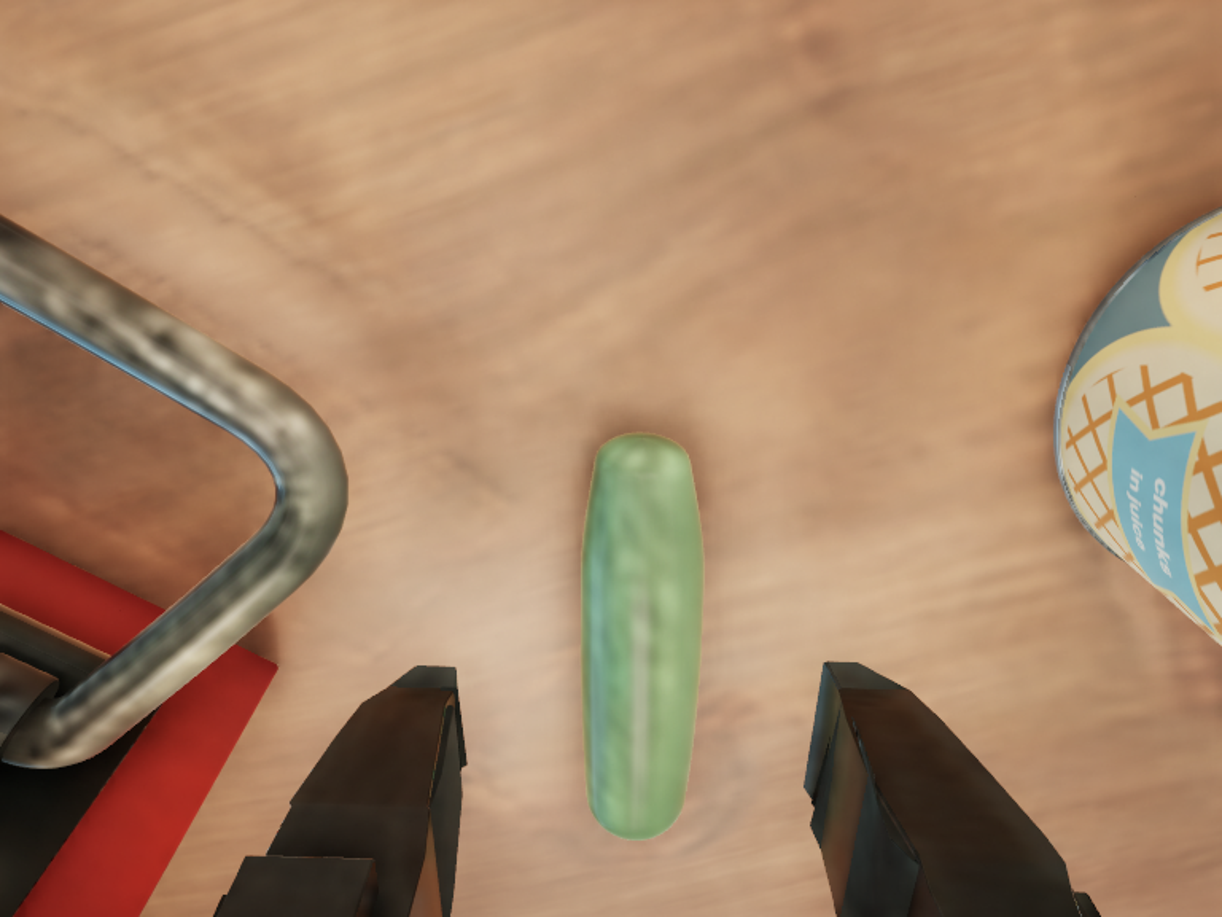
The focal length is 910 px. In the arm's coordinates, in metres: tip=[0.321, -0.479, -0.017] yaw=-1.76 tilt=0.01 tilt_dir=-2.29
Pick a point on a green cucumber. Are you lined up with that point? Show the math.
Green cucumber: at (627, 527)
Spot straight below the gripper: (636, 688)
Offset right in the image ≈ -0.002 m
Offset up in the image ≈ 0.026 m
Image right, in the arm's axes = (cos(yaw), sin(yaw)) = (cos(-1.76), sin(-1.76)) = (-0.188, -0.982)
Image up, in the arm's axes = (-sin(yaw), cos(yaw)) = (0.982, -0.188)
Move = offset right × image right + offset up × image up = -0.002 × (-0.188, -0.982) + 0.026 × (0.982, -0.188) = (0.026, -0.003) m
Goal = tip + move = (0.321, -0.479) + (0.026, -0.003) = (0.347, -0.482) m
Length of the move = √(0.026² + (-0.003)²) = 0.026 m
Lined up (within 0.02 m)? 0.026 ≥ 0.02, so no
